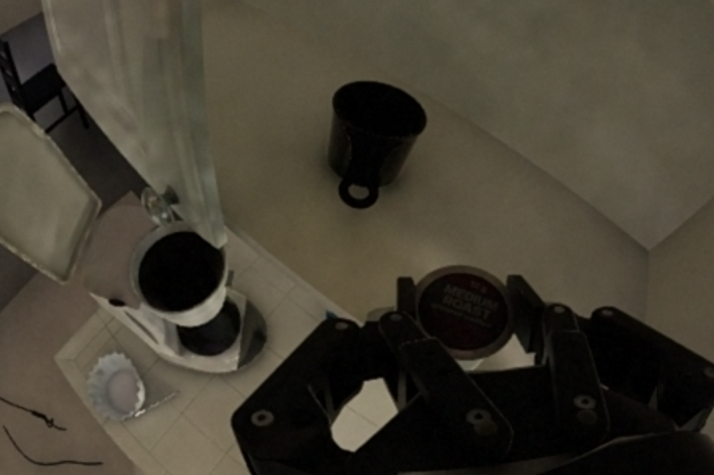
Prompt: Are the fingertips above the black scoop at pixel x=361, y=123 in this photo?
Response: no

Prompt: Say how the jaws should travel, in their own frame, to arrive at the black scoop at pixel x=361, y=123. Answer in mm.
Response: 62 to the left, 86 up, 182 forward

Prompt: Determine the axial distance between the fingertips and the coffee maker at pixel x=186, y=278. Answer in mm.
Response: 269

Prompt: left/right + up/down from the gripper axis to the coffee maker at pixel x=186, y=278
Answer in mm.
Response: 337 to the left, 114 down

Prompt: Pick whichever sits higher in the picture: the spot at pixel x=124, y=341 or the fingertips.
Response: the fingertips

